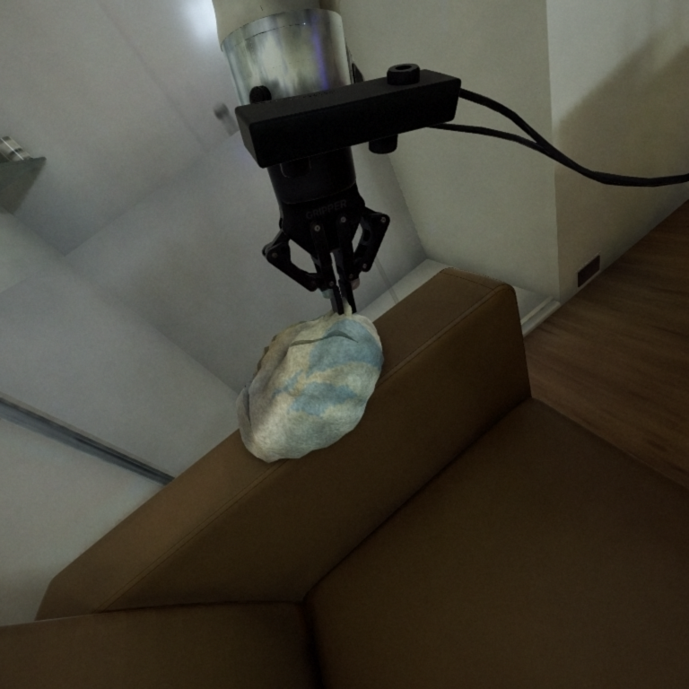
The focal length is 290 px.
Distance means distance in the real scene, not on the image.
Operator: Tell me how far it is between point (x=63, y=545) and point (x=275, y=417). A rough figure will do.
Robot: ~19 in.
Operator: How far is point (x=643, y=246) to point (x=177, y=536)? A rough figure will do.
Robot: ~64 in.
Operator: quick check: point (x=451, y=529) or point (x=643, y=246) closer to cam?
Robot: Point (x=451, y=529).
